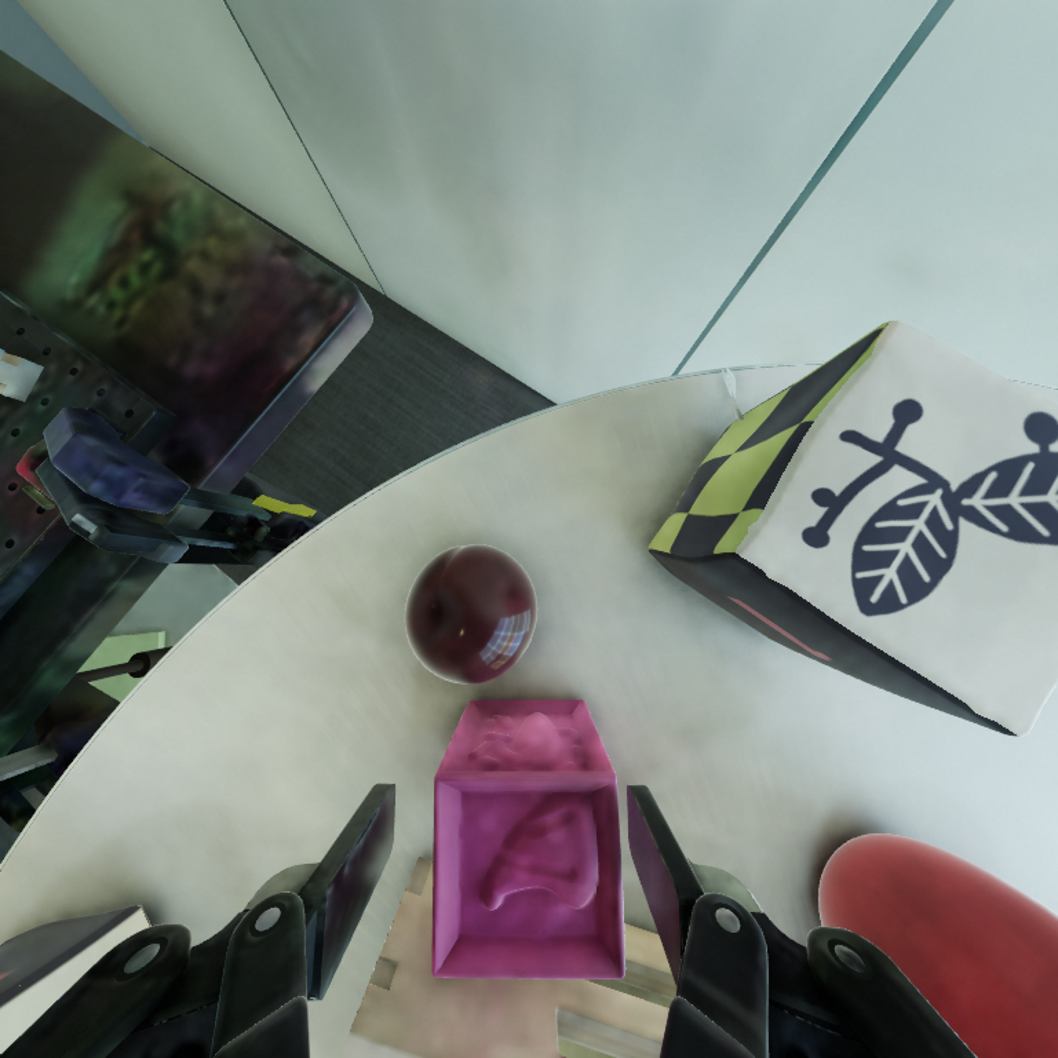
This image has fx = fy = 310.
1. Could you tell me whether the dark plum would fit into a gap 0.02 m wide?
No
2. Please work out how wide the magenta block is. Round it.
0.06 m
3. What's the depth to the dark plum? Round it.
0.11 m
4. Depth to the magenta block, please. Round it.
0.10 m
